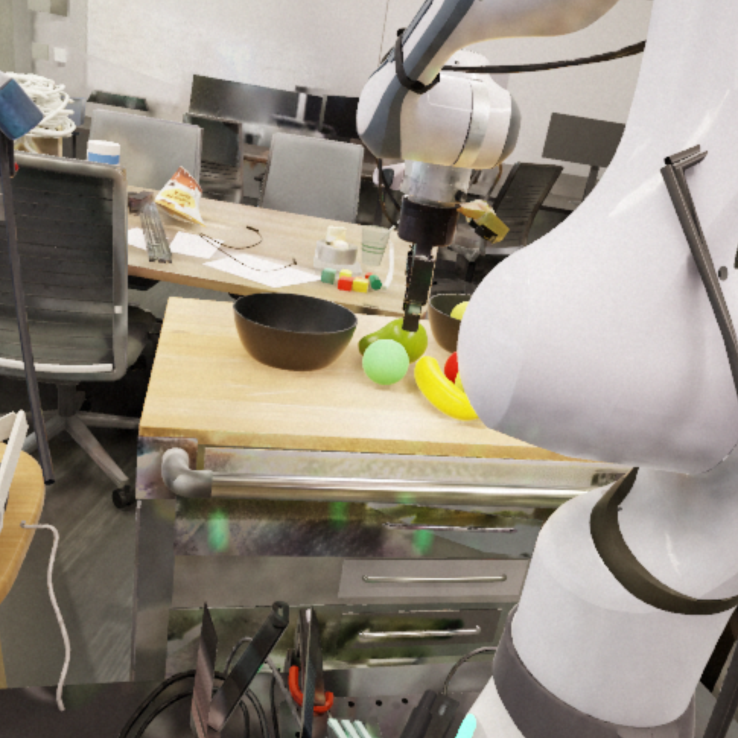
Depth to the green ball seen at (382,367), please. 897 mm
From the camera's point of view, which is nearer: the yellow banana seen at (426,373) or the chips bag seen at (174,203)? The yellow banana
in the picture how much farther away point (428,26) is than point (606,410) 330 mm
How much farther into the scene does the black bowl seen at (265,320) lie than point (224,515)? 253 mm
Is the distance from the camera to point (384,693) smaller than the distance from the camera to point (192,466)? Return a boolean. True
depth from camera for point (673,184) 319 mm
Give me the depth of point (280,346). 894 mm
